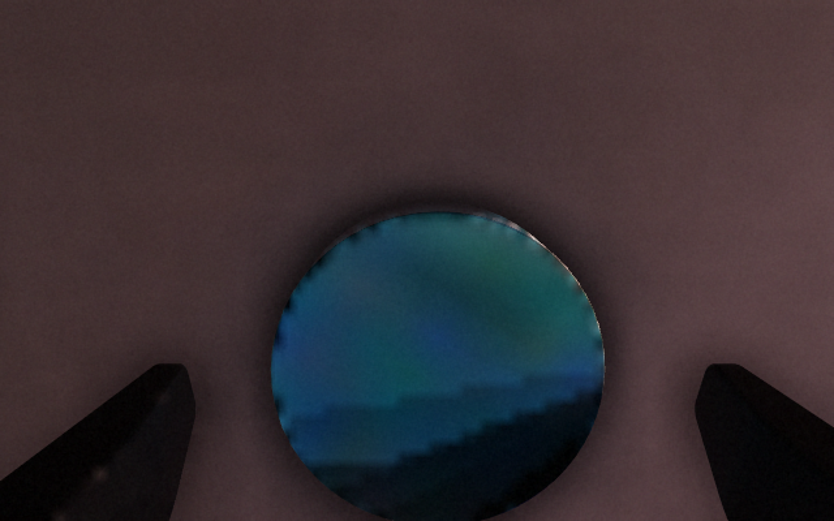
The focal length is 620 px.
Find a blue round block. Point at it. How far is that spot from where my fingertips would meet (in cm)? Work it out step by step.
Where the fingertips would meet: pixel (445, 388), depth ≈ 9.6 cm
Blue round block: pixel (422, 394), depth ≈ 9.5 cm
Forward = object depth - fingertip depth = 9.5 - 9.6 = -0.1 cm
Right of the fingertips ≈ -0.4 cm
Down from the fingertips ≈ 0.1 cm
Total distance = sqrt(forward^2 + right^2 + down^2) = sqrt((-0.1)^2 + (-0.4)^2 + 0.1^2) = 0.4 cm
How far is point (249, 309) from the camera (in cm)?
10.7
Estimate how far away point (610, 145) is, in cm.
10.2
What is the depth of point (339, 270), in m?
0.091
